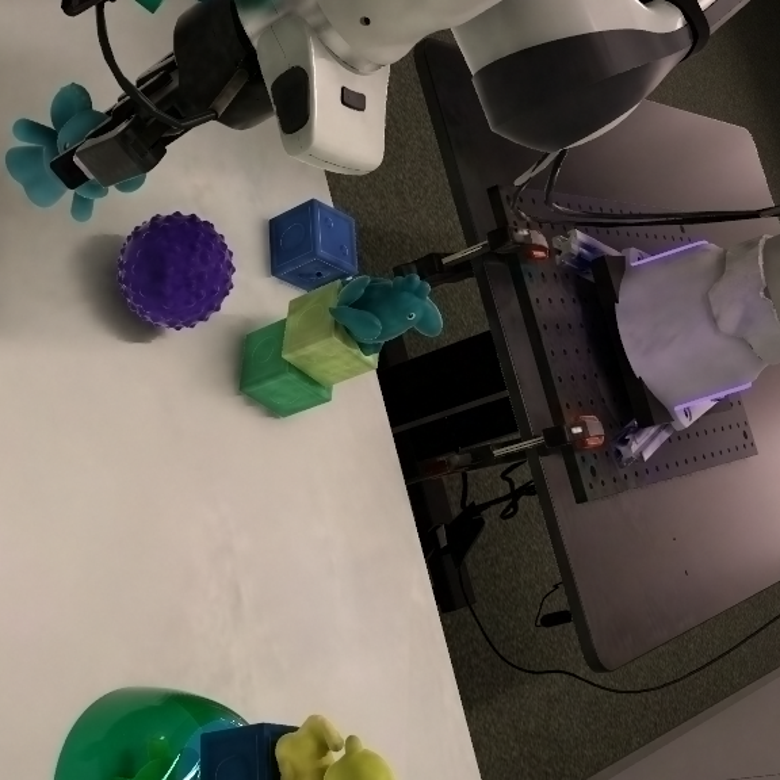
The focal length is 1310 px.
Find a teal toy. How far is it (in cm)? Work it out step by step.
Pixel: (406, 301)
Opposite edges: (339, 322), (427, 295)
Span in the image = sqrt((427 - 339)^2 + (322 - 295)^2) = 92 px
True span ≈ 6.8 cm
Distance from the camera = focal length * true span / span in the image = 1310 * 6.8 / 92 = 96.8 cm
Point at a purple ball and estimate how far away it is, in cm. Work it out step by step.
Pixel: (190, 270)
Opposite edges: (134, 228), (216, 311)
Span in the image = sqrt((216 - 134)^2 + (311 - 228)^2) = 117 px
True span ≈ 8.4 cm
Distance from the camera = focal length * true span / span in the image = 1310 * 8.4 / 117 = 94.1 cm
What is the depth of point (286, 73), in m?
0.667
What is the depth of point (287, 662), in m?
0.998
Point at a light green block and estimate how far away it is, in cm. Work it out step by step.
Pixel: (328, 366)
Opposite edges: (303, 294), (342, 381)
Span in the image = sqrt((342 - 303)^2 + (381 - 294)^2) = 95 px
True span ≈ 7.5 cm
Distance from the camera = focal length * true span / span in the image = 1310 * 7.5 / 95 = 103.4 cm
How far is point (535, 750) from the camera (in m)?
2.369
